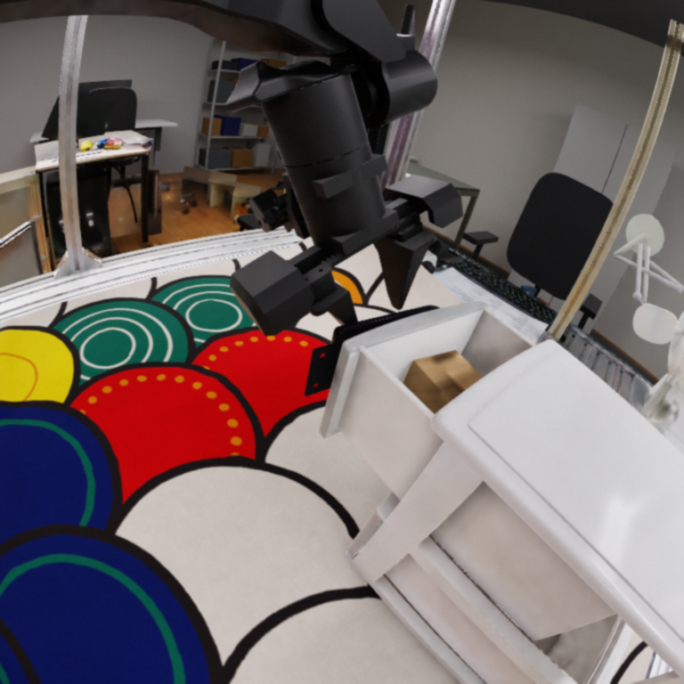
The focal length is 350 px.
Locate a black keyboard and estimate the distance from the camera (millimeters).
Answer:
(510,295), 791 millimeters

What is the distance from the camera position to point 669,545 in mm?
111

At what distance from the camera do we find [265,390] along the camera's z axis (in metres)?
0.417

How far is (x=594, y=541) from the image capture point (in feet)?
0.375

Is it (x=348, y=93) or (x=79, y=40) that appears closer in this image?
(x=348, y=93)

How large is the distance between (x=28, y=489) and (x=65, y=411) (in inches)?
4.19

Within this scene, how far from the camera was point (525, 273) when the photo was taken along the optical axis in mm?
1558

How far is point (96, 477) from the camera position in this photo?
0.881 feet

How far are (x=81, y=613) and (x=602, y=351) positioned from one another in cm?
105.4

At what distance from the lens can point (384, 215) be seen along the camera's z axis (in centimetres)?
22.8

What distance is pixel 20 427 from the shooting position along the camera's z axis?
10.59 inches

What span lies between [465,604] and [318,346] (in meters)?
0.387

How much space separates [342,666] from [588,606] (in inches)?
7.53

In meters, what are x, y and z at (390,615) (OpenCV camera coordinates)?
(0.041, 0.233, 0.237)

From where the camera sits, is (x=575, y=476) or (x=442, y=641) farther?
(x=442, y=641)

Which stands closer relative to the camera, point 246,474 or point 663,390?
point 246,474

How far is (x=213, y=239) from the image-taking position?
72.9 cm

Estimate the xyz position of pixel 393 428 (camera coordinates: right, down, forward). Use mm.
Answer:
(31, 52, 208)
